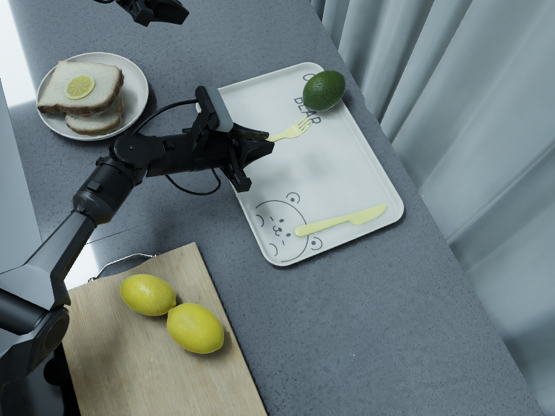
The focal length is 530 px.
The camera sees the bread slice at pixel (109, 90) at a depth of 911 mm.
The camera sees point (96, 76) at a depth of 933 mm.
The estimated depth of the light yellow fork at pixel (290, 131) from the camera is 865 mm.
